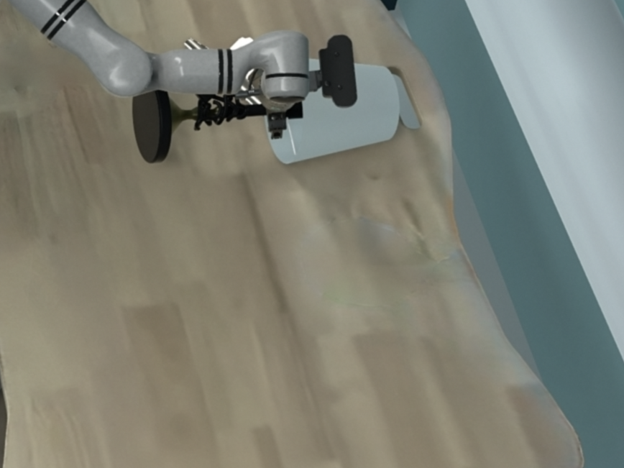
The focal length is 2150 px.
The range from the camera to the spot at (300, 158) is 314 cm.
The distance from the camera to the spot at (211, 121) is 312 cm.
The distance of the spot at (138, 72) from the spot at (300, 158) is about 51 cm.
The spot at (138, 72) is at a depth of 268 cm.
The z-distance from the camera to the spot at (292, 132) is 323 cm.
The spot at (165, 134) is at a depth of 303 cm.
